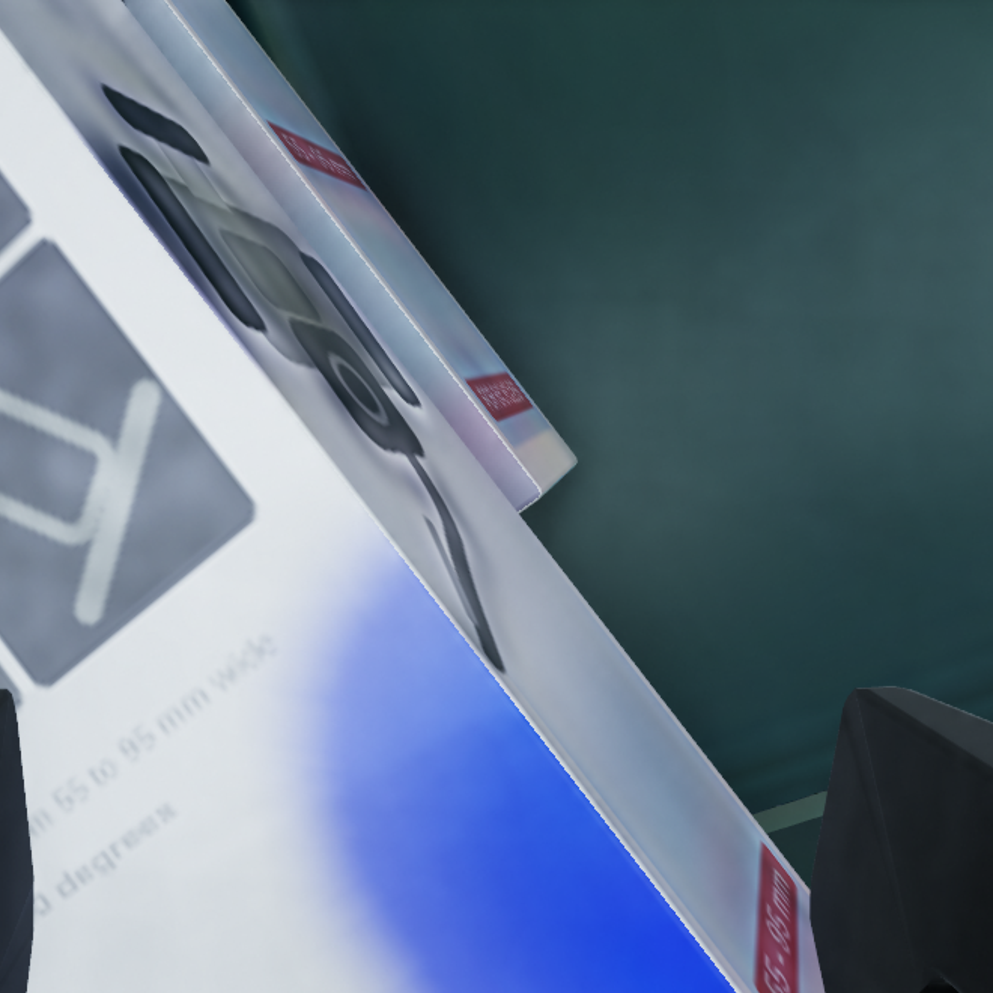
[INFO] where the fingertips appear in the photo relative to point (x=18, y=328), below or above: below
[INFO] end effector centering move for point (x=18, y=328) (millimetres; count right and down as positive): [-27, -9]
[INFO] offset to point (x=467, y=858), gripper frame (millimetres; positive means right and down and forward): [5, 22, 23]
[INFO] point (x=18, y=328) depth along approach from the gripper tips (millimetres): 43
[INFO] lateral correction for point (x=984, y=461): right
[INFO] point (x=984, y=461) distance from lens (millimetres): 178
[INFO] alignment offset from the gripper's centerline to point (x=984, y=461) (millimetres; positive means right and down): [66, 26]
